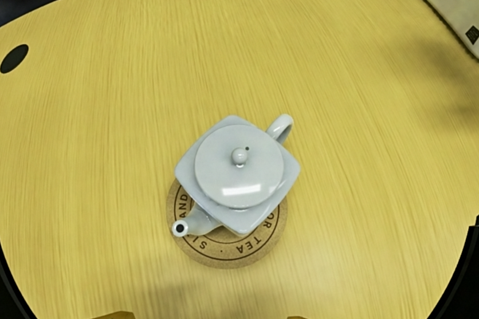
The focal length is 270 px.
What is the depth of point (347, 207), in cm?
21.9
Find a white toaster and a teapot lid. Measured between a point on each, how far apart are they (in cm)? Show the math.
White toaster: pixel (471, 11), depth ≈ 26.3 cm
Teapot lid: pixel (246, 178), depth ≈ 14.5 cm
Difference in the image plane ≈ 46.8 cm
Depth difference = 26.3 - 14.5 = 11.8 cm
Distance = √(difference in the image plane² + depth difference²) = √(46.8² + 11.8²) = 48.3 cm
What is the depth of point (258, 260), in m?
0.201
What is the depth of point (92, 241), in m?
0.207
